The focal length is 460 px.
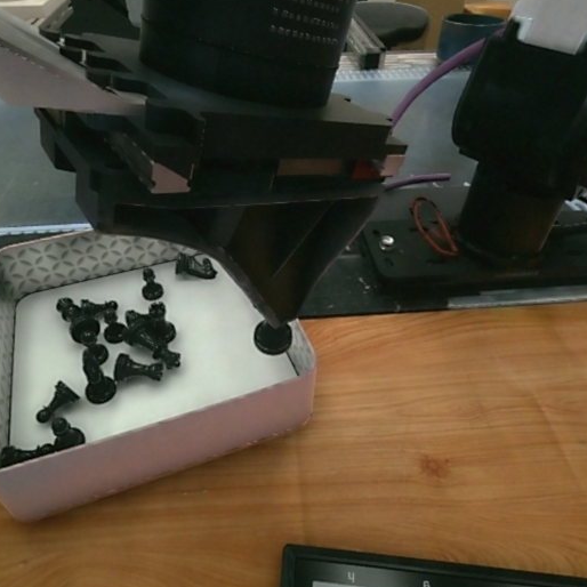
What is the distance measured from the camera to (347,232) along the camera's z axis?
0.579 ft

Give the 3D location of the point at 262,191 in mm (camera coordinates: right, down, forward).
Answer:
(-9, -29, 130)

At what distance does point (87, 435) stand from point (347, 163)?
0.212 meters

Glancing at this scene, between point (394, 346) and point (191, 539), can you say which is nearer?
point (191, 539)

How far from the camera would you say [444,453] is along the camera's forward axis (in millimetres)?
264

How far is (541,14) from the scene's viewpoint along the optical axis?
0.812ft

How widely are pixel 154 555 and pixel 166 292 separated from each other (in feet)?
0.581

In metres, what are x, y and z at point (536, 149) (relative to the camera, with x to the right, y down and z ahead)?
(0.135, -0.081, 0.261)

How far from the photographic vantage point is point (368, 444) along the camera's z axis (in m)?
0.265

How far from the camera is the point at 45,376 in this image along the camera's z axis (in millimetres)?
282

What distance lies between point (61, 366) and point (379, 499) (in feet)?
0.685

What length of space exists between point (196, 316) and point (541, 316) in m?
0.250

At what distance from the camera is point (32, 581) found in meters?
0.208

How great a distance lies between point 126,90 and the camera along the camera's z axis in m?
0.103

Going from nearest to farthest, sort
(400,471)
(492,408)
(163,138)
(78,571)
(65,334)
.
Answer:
(163,138) < (78,571) < (400,471) < (492,408) < (65,334)

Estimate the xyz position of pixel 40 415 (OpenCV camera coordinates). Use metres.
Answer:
(-0.144, 0.069, 0.254)

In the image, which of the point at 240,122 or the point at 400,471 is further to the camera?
the point at 400,471

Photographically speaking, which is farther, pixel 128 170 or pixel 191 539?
pixel 191 539

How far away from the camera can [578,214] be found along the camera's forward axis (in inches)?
15.66

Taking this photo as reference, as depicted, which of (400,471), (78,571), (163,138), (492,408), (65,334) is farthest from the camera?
(65,334)

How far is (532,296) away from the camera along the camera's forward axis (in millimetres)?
358

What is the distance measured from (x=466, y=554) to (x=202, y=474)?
0.448 feet

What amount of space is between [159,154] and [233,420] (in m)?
0.174
